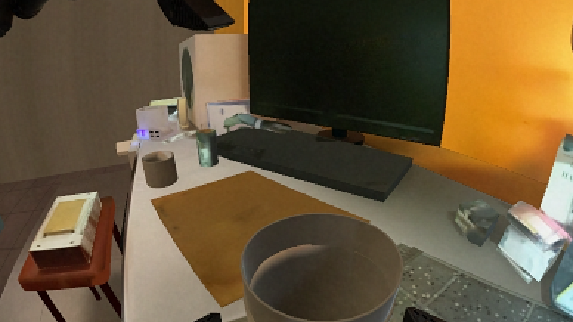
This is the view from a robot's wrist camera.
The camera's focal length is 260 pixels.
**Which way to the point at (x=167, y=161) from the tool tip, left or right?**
Left, I think.

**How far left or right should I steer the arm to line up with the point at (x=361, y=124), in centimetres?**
11.8 cm to the right, more or less.

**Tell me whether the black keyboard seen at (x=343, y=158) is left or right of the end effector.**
Should be right.

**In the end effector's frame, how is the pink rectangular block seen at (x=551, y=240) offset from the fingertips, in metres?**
It's 0.260 m to the right, 0.018 m down and 0.057 m forward.

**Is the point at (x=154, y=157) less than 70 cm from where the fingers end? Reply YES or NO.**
YES

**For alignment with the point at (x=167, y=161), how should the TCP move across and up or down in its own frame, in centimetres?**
Aligning the claw with the point at (x=167, y=161) in the gripper's frame takes 21.6 cm to the left and 4.3 cm up.

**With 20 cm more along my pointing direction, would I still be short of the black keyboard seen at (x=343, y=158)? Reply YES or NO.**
YES

